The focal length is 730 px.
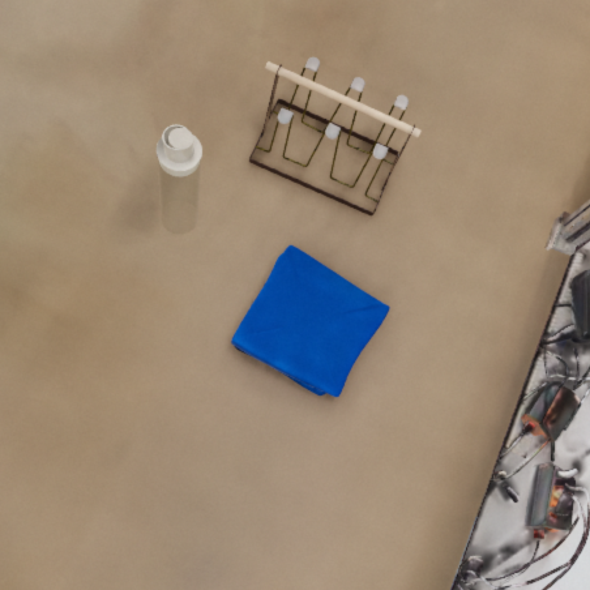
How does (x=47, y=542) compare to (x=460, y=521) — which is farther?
(x=460, y=521)

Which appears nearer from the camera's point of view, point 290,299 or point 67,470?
point 67,470

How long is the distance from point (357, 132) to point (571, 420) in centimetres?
59.5

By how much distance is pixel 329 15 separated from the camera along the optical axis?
1.324 meters

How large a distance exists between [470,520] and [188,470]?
0.427 metres

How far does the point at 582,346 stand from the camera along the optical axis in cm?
122.4

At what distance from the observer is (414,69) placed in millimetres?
1316

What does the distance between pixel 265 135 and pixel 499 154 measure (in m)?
0.419

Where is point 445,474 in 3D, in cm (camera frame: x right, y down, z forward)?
(22.9, 27.3, 110.5)

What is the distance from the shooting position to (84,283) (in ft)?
3.632

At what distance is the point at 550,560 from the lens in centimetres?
110.9

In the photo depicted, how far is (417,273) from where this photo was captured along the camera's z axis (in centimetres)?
119.7

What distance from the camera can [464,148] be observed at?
128.3cm

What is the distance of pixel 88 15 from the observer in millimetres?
1247

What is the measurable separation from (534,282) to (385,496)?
443 mm

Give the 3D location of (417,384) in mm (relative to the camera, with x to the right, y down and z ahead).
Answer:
(192, 140, 1141)

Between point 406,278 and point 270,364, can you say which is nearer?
point 270,364

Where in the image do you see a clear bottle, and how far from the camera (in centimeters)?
(182, 202), 104.1 centimeters

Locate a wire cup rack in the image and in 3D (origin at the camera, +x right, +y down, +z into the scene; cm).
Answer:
(312, 65), at (2.7, -34.7, 109.6)

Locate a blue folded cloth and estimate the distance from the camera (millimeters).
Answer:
(320,341), 1111 millimeters
